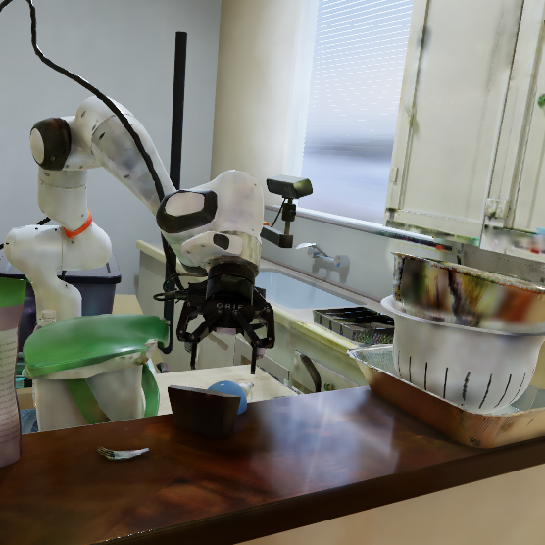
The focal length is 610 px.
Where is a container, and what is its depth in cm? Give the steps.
Location: (72, 373)
Opposite edges: (25, 377), (147, 360)
Size in pixels = sqrt((147 - 25)^2 + (377 - 360)^2) = 123 px
True size: about 17.9 cm
Distance = focal length * true size / size in pixels = 610 * 17.9 / 123 = 88.8 cm
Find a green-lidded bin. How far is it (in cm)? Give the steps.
Location: (99, 336)
Opposite edges: (22, 353), (169, 322)
Size in pixels = sqrt((169 - 22)^2 + (353 - 322)^2) = 150 px
True size: about 25.4 cm
Distance = focal length * true size / size in pixels = 610 * 25.4 / 150 = 103.3 cm
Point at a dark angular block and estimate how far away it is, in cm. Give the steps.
Location: (215, 410)
Opposite edges: (170, 404), (236, 419)
Size in pixels = sqrt((236 - 170)^2 + (419 - 404)^2) = 68 px
True size: about 9.2 cm
Distance = focal length * true size / size in pixels = 610 * 9.2 / 68 = 82.5 cm
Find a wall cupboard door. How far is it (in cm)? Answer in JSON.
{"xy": [472, 82], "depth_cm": 163.9}
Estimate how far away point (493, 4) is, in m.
1.569
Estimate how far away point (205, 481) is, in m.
0.706
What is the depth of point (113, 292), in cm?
181.5
